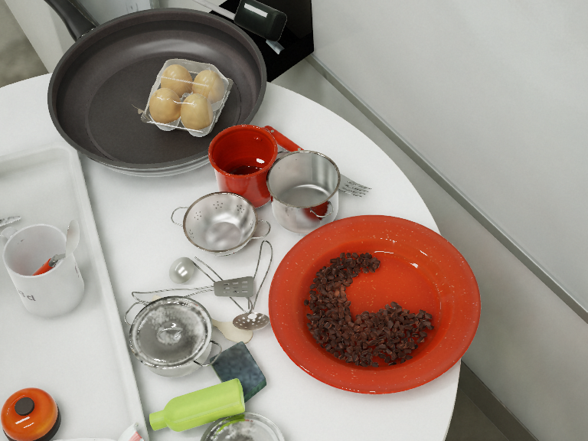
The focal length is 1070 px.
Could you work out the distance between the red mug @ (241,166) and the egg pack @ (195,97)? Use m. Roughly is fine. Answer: 0.1 m.
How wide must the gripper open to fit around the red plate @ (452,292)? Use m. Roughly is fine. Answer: 0.3 m.
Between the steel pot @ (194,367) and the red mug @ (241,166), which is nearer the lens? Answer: The steel pot.
